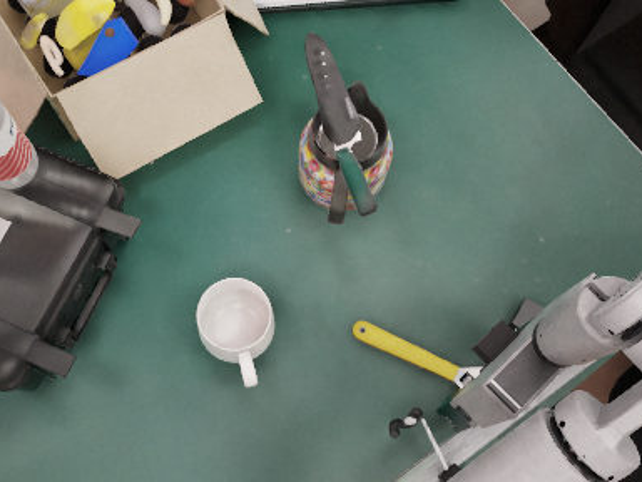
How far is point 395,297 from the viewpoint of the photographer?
1.003 m

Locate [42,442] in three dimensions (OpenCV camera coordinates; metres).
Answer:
(-0.335, 0.242, 0.923)

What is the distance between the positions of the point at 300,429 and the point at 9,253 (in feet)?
1.308

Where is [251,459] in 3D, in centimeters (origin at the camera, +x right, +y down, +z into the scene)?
(-8.3, 26.2, 93.0)

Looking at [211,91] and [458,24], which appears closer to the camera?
[211,91]

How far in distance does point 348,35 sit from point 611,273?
0.487 m

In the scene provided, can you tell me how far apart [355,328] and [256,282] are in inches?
5.51

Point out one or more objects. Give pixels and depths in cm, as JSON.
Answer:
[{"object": "yellow adjustable wrench", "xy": [363, 330], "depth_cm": 98.0}, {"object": "white mug", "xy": [221, 312], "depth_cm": 97.7}]

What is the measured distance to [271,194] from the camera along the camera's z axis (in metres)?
1.039

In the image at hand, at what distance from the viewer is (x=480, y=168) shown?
3.499 ft

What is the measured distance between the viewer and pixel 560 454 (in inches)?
21.26

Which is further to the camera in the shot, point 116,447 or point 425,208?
point 425,208

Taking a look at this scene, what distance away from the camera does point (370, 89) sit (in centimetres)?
109.7

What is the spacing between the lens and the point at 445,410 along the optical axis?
2.879 feet

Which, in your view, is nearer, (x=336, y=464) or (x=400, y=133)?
(x=336, y=464)

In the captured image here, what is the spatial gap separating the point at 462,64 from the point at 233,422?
23.21 inches

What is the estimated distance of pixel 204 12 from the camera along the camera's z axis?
1079 millimetres

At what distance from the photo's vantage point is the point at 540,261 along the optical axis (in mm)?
1028
